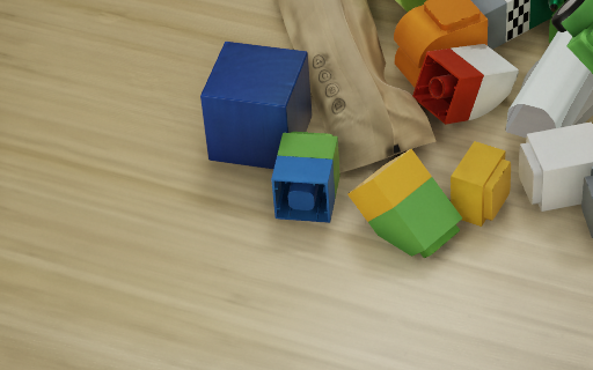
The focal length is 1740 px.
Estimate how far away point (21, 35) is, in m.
1.12
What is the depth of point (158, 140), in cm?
104.3
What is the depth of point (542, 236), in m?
0.97
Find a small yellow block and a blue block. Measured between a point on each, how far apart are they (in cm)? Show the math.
Small yellow block: at (483, 189), depth ≈ 95.6 cm
Blue block: at (255, 108), depth ≈ 98.6 cm
Difference in the image plane ≈ 13.4 cm
Depth difference = 98.6 - 95.6 = 3.0 cm
Total distance = √(difference in the image plane² + depth difference²) = √(13.4² + 3.0²) = 13.7 cm
